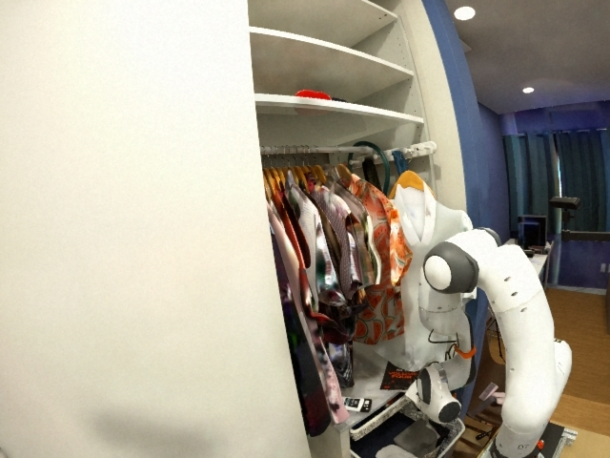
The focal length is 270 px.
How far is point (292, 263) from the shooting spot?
2.154ft

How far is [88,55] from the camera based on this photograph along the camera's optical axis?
10.01 inches

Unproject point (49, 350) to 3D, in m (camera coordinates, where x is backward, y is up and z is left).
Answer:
(-0.243, -0.189, 0.398)

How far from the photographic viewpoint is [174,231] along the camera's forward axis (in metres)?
0.360

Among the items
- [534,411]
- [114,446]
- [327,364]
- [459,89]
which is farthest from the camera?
[459,89]

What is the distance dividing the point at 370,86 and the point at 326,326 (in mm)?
879

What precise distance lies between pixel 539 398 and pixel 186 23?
87.1 cm

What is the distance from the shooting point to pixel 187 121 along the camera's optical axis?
35.9cm

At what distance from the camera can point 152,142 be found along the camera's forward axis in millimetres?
333

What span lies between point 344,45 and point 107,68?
105.9cm

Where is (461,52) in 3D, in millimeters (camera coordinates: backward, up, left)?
(-717, 657, -586)

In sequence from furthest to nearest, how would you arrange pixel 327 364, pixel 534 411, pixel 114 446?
pixel 327 364 > pixel 114 446 > pixel 534 411

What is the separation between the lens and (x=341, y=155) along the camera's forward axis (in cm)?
124.9

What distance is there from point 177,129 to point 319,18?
817 millimetres

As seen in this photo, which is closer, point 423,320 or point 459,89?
point 423,320

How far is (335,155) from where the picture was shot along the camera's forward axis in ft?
4.218

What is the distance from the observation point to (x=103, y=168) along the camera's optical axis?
29.7cm

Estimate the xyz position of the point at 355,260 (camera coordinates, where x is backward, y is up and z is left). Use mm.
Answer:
(-624, -76, -122)

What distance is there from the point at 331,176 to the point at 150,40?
65.9cm

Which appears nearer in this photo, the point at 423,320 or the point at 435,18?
the point at 423,320

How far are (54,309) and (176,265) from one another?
219 millimetres

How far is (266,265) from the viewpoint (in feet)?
1.448

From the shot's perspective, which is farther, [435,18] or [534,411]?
[435,18]
